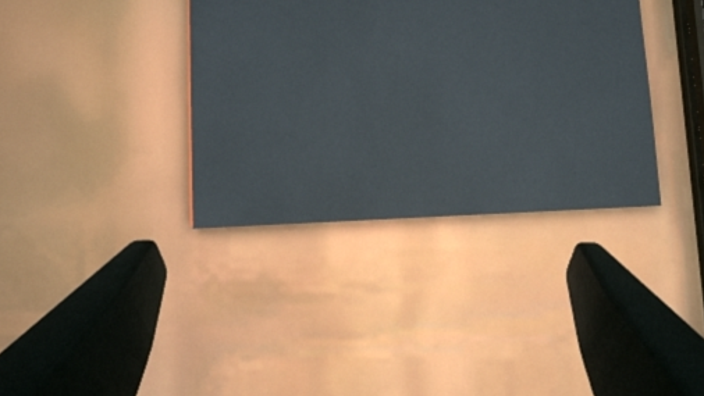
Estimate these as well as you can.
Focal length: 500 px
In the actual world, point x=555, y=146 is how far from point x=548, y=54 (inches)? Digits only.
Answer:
2.5
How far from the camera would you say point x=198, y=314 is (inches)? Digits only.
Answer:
11.8
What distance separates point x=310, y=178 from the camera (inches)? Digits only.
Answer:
12.0
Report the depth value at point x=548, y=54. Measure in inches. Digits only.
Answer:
12.9
